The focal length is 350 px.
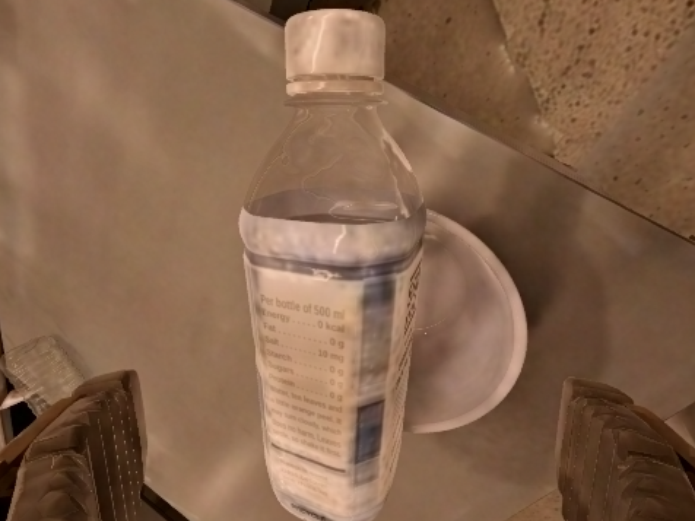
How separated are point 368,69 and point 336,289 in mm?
64

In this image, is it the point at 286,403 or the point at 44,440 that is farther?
the point at 286,403

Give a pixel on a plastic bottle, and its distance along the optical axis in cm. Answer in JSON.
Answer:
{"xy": [305, 298], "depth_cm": 11.1}

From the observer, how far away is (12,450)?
5.9cm

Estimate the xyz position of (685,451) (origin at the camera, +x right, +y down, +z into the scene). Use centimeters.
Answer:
(6.2, 3.5, 6.5)

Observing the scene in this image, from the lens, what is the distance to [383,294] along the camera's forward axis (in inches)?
4.31

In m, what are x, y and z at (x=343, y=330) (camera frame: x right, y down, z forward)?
(-0.001, 0.023, 0.111)

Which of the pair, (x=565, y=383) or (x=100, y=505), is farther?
(x=565, y=383)

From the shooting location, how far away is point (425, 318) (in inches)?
9.09

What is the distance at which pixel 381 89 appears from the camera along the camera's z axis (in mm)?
113

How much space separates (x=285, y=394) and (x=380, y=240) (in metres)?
0.071

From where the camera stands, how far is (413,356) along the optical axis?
0.227 metres

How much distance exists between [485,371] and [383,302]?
0.103 m

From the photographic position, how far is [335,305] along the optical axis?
0.108 m

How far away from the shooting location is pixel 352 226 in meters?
0.100

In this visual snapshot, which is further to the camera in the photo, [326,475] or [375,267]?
[326,475]

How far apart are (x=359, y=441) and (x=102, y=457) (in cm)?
8.8

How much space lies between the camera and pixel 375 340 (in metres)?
0.115
